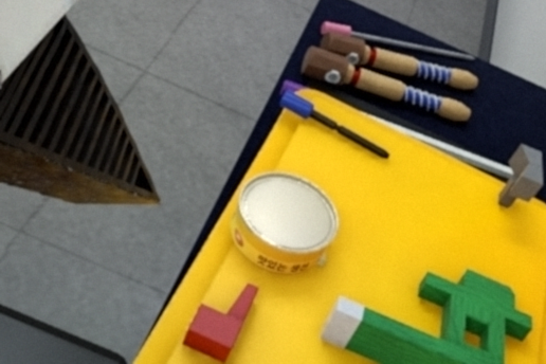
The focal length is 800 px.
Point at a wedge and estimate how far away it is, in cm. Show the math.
Position in the image: (224, 328)
Edges: (198, 306), (242, 325)
Apparent size = sqrt((242 - 198)**2 + (325 - 306)**2) = 48 px
Actual size ~ 3.0 cm
Depth = focal length * actual size / apparent size = 800 * 3.0 / 48 = 50.0 cm
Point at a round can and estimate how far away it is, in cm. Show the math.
Position in the image: (281, 234)
Edges: (236, 208), (332, 240)
Apparent size = sqrt((332 - 236)**2 + (240 - 208)**2) = 101 px
Actual size ~ 7.2 cm
Depth = focal length * actual size / apparent size = 800 * 7.2 / 101 = 57.0 cm
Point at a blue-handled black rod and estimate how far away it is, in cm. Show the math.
Position in the image: (296, 106)
Edges: (282, 96), (389, 157)
Apparent size = sqrt((389 - 282)**2 + (157 - 96)**2) = 123 px
Actual size ~ 10.6 cm
Depth = focal length * actual size / apparent size = 800 * 10.6 / 123 = 68.9 cm
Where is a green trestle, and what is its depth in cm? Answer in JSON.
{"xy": [474, 306], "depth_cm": 59.2}
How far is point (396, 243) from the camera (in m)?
0.635
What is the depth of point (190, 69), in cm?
209.3
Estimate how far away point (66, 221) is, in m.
1.621
